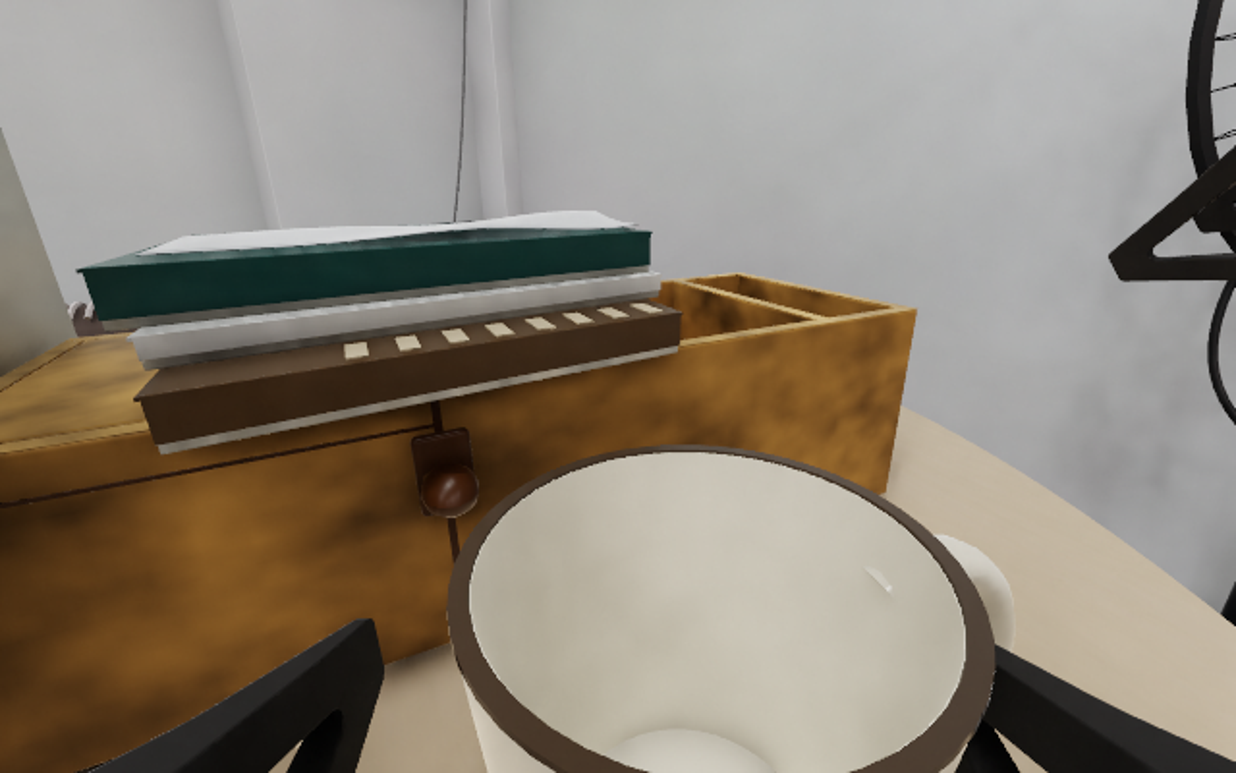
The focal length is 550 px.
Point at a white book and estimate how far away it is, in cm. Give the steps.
Location: (325, 325)
Opposite edges: (135, 350), (658, 292)
Apparent span = √((658 − 135)² + (350 − 292)²) = 526 px
Real span ≈ 13.9 cm
Distance = focal length × real span / apparent span = 550 × 13.9 / 526 = 14.5 cm
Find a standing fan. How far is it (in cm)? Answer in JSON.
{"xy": [1204, 24], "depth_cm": 50.4}
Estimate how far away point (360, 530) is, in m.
0.154
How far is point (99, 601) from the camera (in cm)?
13.1
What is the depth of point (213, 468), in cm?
13.3
